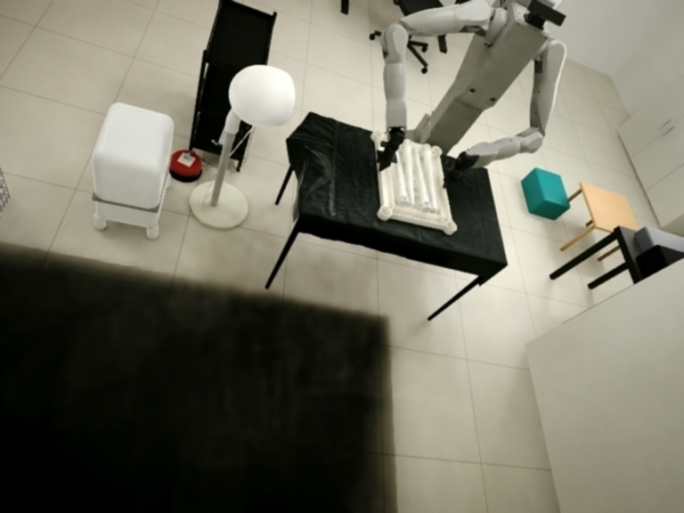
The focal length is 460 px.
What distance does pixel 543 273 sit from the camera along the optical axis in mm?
3584

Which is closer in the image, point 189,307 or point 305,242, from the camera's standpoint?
point 189,307

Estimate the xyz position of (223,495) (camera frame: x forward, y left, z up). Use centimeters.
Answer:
(203.2, 52.1, -104.8)

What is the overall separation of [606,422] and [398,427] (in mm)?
1088

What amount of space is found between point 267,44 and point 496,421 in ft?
8.373

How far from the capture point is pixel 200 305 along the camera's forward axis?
2442 mm

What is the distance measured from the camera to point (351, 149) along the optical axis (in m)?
2.373

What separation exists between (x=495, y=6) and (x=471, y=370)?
79.86 inches

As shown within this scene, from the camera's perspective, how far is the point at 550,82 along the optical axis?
2.286m

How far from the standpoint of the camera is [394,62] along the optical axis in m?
2.078

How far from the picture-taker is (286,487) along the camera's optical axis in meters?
2.141

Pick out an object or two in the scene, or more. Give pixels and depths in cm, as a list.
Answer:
- standing fan [254, 105]: 205.9 cm
- white table leg [408, 148]: 241.7 cm
- red round disc [186, 163]: 276.3 cm
- white rounded box [127, 138]: 213.8 cm

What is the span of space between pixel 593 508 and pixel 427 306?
53.98 inches

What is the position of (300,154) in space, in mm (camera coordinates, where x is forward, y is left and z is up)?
(2248, 201, 494)

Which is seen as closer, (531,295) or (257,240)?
(257,240)

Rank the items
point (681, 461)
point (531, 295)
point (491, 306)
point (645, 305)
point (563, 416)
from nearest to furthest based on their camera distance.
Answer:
point (681, 461) → point (645, 305) → point (563, 416) → point (491, 306) → point (531, 295)

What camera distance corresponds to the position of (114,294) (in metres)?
2.309

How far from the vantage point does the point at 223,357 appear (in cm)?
234.4
